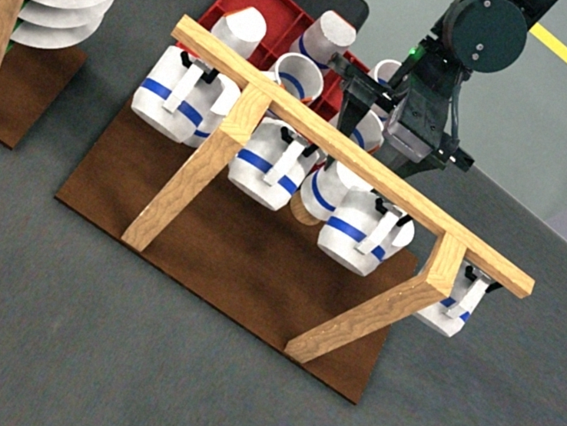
So how far away from us is the wooden rack at pixel (297, 314) in this picture? Report lengths in inches. Answer in a sentence.
Answer:
Relative to the camera, the wooden rack at pixel (297, 314) sits at a depth of 33.0 inches.
How far from the camera would you say the cup at pixel (164, 108) is? Report lengths in inches. Answer in a sentence.
Answer:
The distance between the lens and the cup at pixel (164, 108) is 25.9 inches.
Could you figure out which of point (237, 369) and point (538, 58) is farther away? Answer in a sentence.
Answer:
As for point (237, 369) and point (538, 58), the farther away is point (538, 58).
Say the depth of point (217, 105). Report lengths in inches. Answer in a sentence.
Answer:
From the look of it, point (217, 105) is 31.6 inches from the camera.
